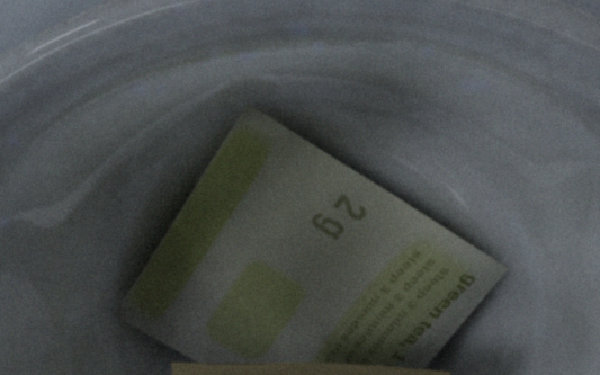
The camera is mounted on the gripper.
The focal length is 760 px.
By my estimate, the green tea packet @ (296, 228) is 152 millimetres from the camera.
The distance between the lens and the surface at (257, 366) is 122 millimetres.
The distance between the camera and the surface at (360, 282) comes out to 157 millimetres.
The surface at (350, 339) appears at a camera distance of 162 millimetres.
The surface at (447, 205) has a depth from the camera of 158 millimetres.
